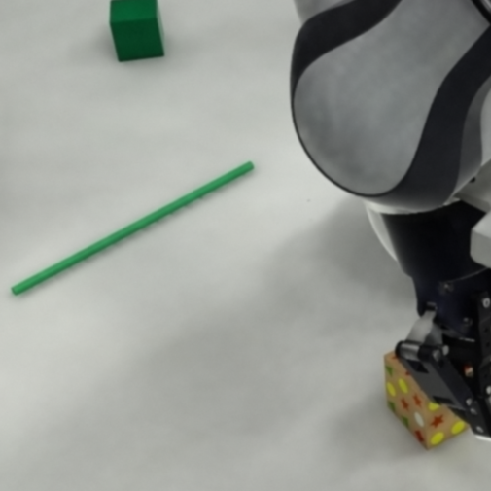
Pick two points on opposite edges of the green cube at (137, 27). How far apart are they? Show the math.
True span ~ 5.5 cm
Endpoints: (110, 31), (162, 25)
Span in pixels = sqrt((162 - 110)**2 + (31 - 25)**2) = 52 px
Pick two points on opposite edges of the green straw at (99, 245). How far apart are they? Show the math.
True span ~ 24.8 cm
Endpoints: (12, 291), (253, 164)
Span in pixels = sqrt((253 - 12)**2 + (291 - 164)**2) = 272 px
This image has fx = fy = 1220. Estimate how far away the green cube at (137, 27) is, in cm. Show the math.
Distance = focal length * true span / span in pixels = 1220 * 5.5 / 52 = 129.0 cm
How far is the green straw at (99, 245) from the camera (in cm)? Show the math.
Distance = focal length * true span / span in pixels = 1220 * 24.8 / 272 = 111.2 cm
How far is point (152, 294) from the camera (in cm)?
102.0
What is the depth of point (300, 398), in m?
0.922
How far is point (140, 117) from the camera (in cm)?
121.7
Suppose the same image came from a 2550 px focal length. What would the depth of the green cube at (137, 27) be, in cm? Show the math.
Distance = focal length * true span / span in pixels = 2550 * 5.5 / 52 = 269.7 cm
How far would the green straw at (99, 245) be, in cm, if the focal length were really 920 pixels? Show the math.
Distance = focal length * true span / span in pixels = 920 * 24.8 / 272 = 83.9 cm
